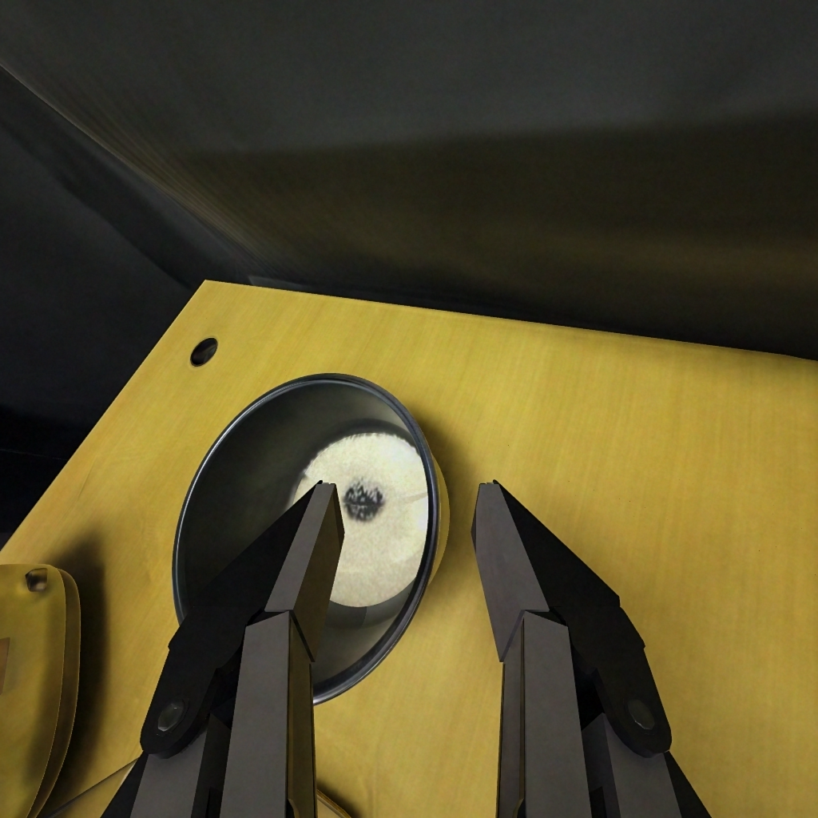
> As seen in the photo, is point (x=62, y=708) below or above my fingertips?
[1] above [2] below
2
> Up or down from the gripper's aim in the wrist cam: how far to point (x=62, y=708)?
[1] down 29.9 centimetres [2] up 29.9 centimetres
1
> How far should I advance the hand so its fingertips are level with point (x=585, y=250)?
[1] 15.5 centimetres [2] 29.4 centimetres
1
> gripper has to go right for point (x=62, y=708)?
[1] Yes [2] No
2
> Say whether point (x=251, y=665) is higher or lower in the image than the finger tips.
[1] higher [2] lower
2
